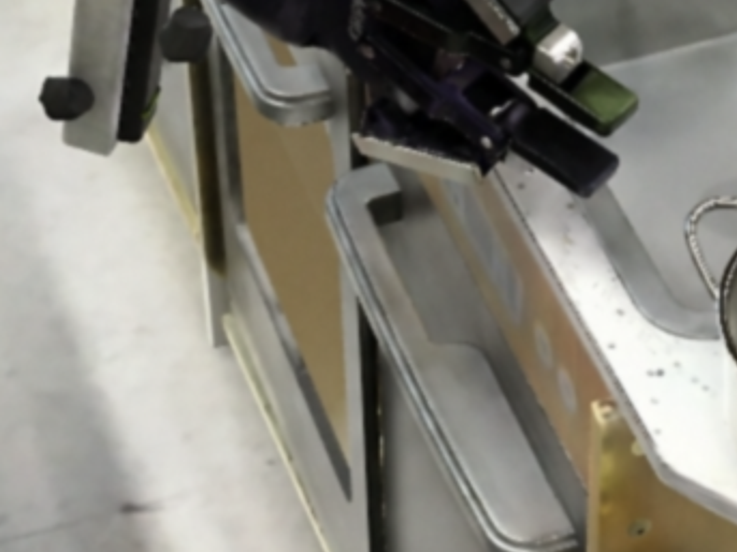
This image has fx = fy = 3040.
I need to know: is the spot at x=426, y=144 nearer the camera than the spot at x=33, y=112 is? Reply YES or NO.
YES.
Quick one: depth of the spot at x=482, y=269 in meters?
1.28 m.
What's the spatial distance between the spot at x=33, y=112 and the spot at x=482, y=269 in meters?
0.87 m.
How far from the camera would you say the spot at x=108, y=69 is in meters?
1.12 m.
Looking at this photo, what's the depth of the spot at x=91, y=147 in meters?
1.15 m.
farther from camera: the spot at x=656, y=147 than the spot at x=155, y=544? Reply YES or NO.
NO.
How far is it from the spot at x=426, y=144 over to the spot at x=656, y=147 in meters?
0.18 m.
